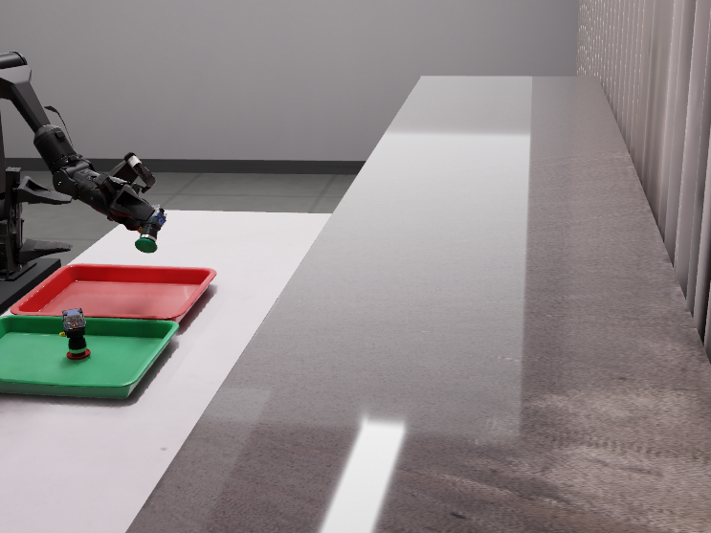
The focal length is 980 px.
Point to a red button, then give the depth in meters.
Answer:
(73,330), 1.540 meters

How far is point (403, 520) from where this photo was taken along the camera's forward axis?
975mm

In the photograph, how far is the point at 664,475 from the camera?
41.17 inches

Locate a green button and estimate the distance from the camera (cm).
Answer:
(157,219), 163.1 cm

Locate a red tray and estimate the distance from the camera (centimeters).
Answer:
(147,295), 182.2 centimeters

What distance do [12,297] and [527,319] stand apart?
98.7 centimetres

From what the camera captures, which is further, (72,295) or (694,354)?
(72,295)

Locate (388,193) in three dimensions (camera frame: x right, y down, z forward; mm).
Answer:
(69, -155, 2095)

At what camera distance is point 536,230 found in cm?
183.9

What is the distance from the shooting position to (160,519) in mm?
982

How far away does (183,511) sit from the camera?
0.994m

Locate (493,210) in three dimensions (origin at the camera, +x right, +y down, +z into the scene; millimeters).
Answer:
(275, -113, 1966)

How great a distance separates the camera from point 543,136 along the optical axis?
8.501ft

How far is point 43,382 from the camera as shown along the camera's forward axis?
1.429m

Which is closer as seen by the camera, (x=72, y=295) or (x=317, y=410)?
(x=317, y=410)

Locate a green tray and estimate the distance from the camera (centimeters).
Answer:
(38, 366), 154.0 centimeters

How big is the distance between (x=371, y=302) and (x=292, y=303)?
12.2 cm

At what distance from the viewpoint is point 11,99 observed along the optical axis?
1.756 metres

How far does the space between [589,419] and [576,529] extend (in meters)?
0.224

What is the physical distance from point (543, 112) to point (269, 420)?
1952 millimetres

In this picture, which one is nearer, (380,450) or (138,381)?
(380,450)
